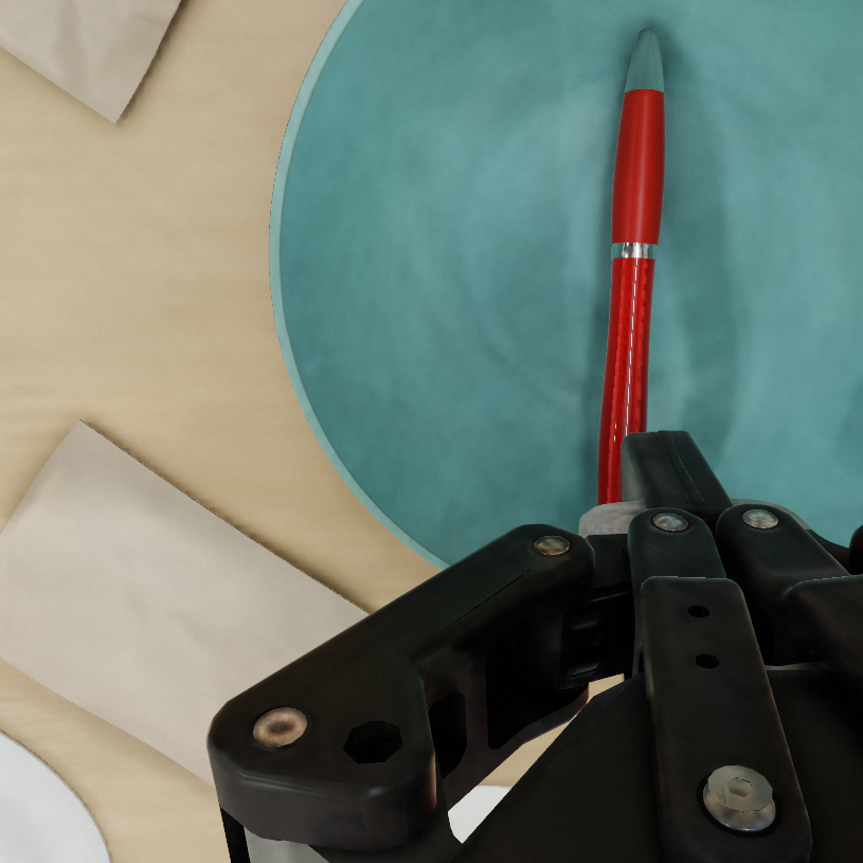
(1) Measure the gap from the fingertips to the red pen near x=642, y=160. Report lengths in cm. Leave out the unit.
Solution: 9
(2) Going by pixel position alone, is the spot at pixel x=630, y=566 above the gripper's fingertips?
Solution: no
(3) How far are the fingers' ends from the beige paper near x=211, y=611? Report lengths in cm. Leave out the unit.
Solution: 19
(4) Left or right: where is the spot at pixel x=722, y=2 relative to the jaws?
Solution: right
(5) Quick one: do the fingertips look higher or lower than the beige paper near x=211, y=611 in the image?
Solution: higher
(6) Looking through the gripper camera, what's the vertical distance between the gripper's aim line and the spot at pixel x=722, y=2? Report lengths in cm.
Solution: up by 9
